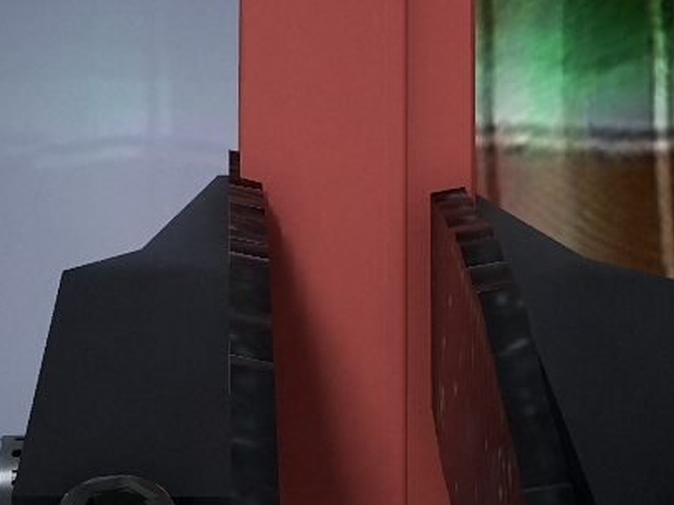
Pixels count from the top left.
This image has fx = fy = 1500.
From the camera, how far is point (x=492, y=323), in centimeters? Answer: 9.4cm
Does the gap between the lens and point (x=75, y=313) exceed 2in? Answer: Yes
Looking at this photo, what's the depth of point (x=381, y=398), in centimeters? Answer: 11.7cm
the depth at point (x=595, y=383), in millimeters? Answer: 87mm
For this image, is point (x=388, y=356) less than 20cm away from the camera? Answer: Yes
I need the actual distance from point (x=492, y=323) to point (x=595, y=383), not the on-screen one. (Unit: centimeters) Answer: 0.9cm
